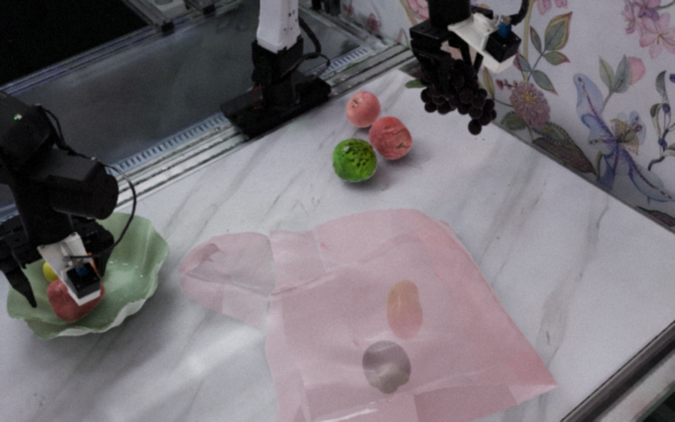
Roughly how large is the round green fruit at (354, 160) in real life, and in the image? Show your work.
Real span ~ 7.3 cm
Endpoints: (332, 160), (377, 160)
Span in pixels = 377 - 332 = 45 px
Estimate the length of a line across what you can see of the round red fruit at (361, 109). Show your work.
Real span ~ 6.5 cm
Endpoints: (349, 122), (376, 96)
Span in pixels = sqrt((376 - 349)**2 + (122 - 96)**2) = 37 px
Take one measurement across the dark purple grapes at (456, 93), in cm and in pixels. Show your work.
Real span ~ 8.0 cm
Endpoints: (437, 111), (477, 74)
Span in pixels = sqrt((477 - 437)**2 + (111 - 74)**2) = 54 px
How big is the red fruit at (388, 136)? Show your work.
Real span ~ 7.5 cm
Endpoints: (374, 122), (405, 153)
Span in pixels = sqrt((405 - 374)**2 + (153 - 122)**2) = 44 px
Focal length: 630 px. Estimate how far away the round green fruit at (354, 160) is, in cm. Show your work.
Distance = focal length * real span / span in pixels = 630 * 7.3 / 45 = 102.2 cm
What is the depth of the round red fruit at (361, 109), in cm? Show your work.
Distance = focal length * real span / span in pixels = 630 * 6.5 / 37 = 110.7 cm
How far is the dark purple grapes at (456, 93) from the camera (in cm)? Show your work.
Distance = focal length * real span / span in pixels = 630 * 8.0 / 54 = 93.3 cm
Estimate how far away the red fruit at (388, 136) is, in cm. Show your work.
Distance = focal length * real span / span in pixels = 630 * 7.5 / 44 = 107.4 cm
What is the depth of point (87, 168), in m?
0.740
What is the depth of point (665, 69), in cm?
85.7
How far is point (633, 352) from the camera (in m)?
0.781
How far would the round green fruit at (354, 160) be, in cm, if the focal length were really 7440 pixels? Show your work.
Distance = focal length * real span / span in pixels = 7440 * 7.3 / 45 = 1206.9 cm
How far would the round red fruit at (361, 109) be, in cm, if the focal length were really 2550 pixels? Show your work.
Distance = focal length * real span / span in pixels = 2550 * 6.5 / 37 = 448.0 cm
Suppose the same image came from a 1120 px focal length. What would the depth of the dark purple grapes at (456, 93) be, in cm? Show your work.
Distance = focal length * real span / span in pixels = 1120 * 8.0 / 54 = 165.9 cm
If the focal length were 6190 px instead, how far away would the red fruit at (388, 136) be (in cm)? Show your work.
Distance = focal length * real span / span in pixels = 6190 * 7.5 / 44 = 1055.1 cm
